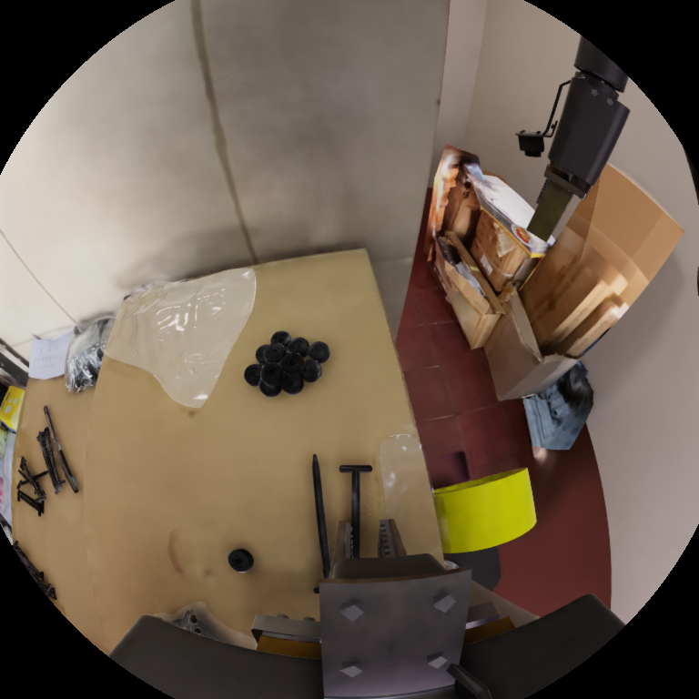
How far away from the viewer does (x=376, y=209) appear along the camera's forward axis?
0.717 ft

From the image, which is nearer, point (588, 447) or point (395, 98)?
point (395, 98)

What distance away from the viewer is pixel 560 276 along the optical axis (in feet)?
2.45

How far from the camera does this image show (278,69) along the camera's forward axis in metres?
0.10

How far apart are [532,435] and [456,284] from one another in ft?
2.62

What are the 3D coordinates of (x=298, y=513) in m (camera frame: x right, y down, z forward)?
(-0.030, 0.098, 0.138)

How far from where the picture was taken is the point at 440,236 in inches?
56.25

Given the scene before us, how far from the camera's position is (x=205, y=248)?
220 mm

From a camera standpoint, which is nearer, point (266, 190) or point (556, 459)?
point (266, 190)

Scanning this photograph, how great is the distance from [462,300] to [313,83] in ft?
4.04

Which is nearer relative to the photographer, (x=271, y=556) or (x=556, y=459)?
(x=271, y=556)

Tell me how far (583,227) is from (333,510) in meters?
1.04

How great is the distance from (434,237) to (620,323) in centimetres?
114.8

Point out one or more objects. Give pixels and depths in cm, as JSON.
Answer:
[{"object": "white handwritten note", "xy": [55, 355], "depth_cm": 23.8}, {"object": "open cardboard box", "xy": [615, 258], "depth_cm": 51.9}, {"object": "empty clear plastic bag", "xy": [170, 327], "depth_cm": 17.6}]

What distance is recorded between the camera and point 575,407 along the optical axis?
39.50 inches

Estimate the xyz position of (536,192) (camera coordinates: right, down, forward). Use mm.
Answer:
(1123, -943, 1147)

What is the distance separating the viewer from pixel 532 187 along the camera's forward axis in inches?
45.78

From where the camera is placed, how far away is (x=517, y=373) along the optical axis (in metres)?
0.98
